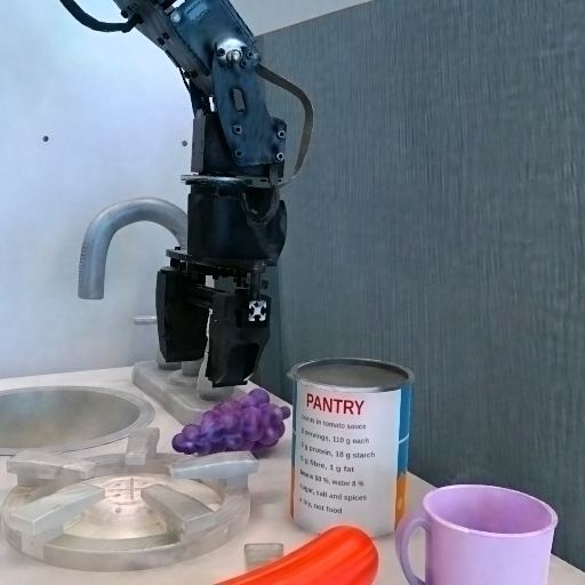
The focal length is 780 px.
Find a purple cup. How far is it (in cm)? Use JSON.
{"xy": [472, 549], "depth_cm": 29.2}
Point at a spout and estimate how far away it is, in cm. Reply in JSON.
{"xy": [93, 243], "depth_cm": 56.8}
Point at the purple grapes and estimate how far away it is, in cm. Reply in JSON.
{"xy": [258, 418], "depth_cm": 49.7}
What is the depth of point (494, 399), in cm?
49.3
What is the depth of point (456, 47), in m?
0.488
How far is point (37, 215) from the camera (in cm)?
66.9
